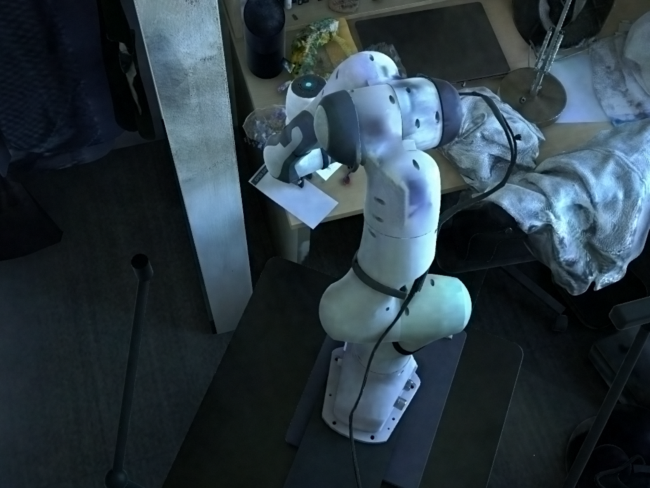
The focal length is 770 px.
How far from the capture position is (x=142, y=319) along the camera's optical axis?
1.260 meters

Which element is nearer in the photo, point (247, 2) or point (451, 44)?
point (247, 2)

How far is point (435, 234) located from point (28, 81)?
0.821 meters

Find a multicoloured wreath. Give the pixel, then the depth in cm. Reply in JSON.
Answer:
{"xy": [308, 35], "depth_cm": 195.8}

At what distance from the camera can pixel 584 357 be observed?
2.455m

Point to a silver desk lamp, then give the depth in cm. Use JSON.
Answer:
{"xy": [543, 96], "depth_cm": 193.2}

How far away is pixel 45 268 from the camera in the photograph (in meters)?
2.514

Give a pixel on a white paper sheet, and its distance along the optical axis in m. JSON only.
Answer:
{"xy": [303, 203], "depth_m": 1.800}

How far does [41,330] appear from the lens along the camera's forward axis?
2419mm

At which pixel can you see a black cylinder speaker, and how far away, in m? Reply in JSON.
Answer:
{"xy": [266, 14], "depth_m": 1.858}

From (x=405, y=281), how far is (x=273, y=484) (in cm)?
58.8

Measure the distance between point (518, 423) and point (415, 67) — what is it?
112.2cm

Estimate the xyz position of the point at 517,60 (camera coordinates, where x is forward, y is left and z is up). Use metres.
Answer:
(2.027, -0.505, 0.482)

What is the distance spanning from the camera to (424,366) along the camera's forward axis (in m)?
1.628

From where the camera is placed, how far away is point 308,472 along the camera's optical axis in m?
1.497

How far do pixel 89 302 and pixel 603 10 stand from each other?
173.8 cm

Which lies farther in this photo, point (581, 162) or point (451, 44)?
point (451, 44)

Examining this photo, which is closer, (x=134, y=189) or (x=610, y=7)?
(x=610, y=7)

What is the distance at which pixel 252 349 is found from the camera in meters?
1.657

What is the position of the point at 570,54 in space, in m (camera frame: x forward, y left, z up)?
(2.044, -0.649, 0.501)

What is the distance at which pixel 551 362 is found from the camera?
2.443 metres
